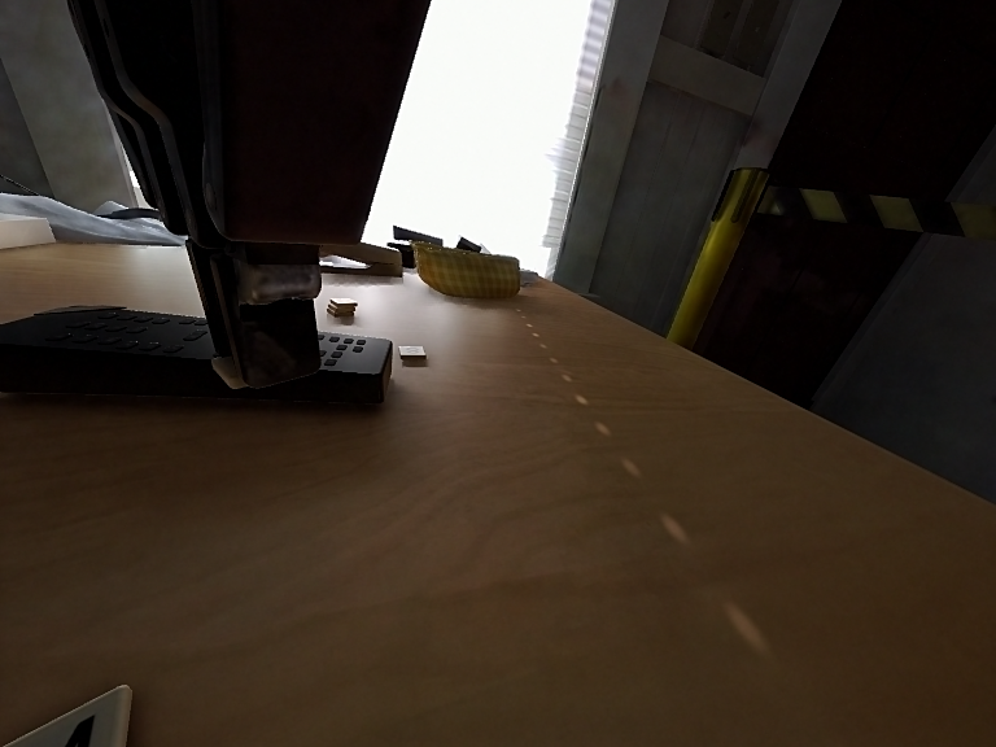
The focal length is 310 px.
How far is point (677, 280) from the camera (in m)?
1.00
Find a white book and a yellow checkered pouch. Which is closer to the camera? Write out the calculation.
White book: pixel (38, 232), depth ≈ 36.0 cm
Yellow checkered pouch: pixel (454, 280), depth ≈ 43.6 cm
Compare the depths: 36.0 < 43.6
Closer: white book
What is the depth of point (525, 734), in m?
0.07
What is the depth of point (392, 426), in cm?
16.0
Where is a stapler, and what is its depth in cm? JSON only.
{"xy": [376, 263], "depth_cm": 48.1}
